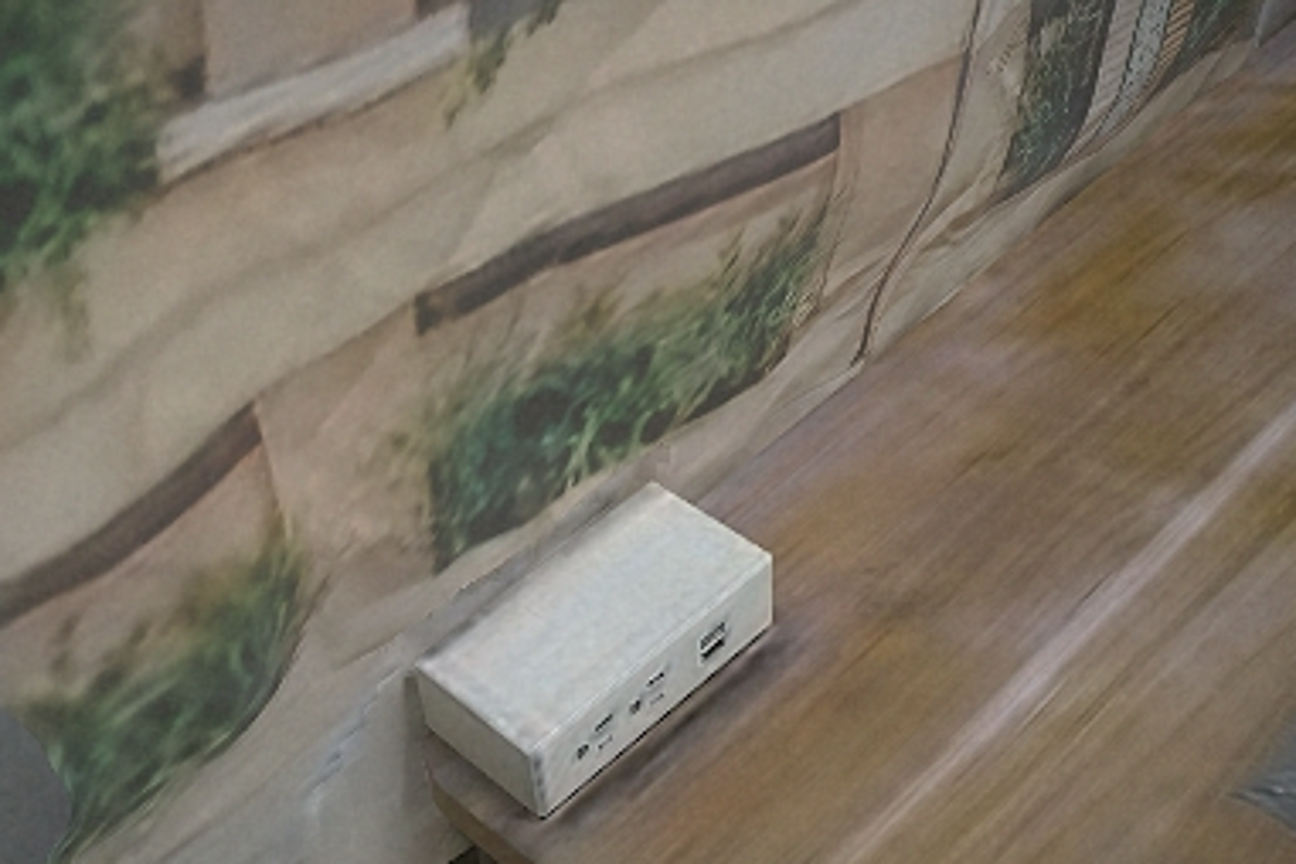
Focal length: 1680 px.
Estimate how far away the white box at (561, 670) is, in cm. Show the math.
Actual size: about 14.7 cm
Opposite edges: (462, 755), (729, 527)
Apparent size = sqrt((729 - 462)^2 + (755 - 527)^2) = 351 px
Distance from the camera = focal length * actual size / apparent size = 1680 * 14.7 / 351 = 70.4 cm
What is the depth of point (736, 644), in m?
0.711
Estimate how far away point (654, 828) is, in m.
0.665
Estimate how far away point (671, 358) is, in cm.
68.6
